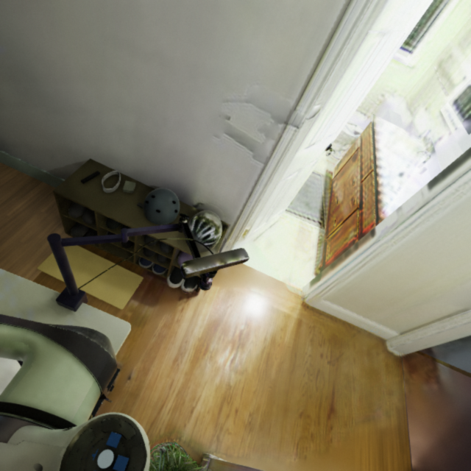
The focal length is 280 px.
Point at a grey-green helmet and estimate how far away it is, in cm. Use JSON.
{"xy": [163, 202], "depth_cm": 158.9}
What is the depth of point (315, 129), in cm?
148.5
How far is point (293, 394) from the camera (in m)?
1.803
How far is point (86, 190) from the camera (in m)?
1.639
